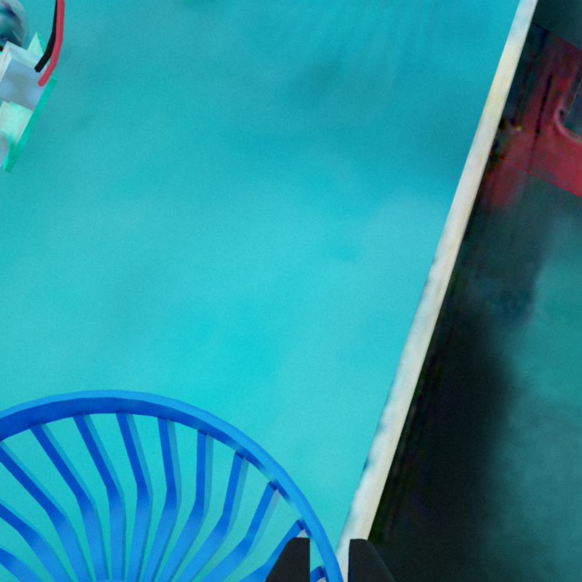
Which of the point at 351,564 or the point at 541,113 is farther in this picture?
the point at 541,113

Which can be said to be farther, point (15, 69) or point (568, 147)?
point (568, 147)

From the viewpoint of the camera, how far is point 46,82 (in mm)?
114

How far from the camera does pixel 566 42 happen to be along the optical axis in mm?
791

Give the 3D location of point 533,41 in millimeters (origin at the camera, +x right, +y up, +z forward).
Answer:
(293, 301, 805)

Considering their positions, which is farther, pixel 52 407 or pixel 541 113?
pixel 541 113

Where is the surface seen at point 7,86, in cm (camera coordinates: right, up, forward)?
(-4.8, 3.5, 11.3)

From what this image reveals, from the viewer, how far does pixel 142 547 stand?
13.1 cm

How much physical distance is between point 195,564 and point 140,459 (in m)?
0.02

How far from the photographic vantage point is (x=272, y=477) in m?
0.11

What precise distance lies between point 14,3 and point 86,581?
0.21 m

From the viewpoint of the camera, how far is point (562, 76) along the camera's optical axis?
32.54 inches

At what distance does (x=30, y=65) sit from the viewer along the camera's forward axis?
0.11 meters

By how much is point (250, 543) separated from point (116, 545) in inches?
1.09

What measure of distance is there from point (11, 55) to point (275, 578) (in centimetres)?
9.3

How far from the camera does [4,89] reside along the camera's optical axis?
0.372ft

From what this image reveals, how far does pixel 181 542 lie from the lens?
13.1 cm
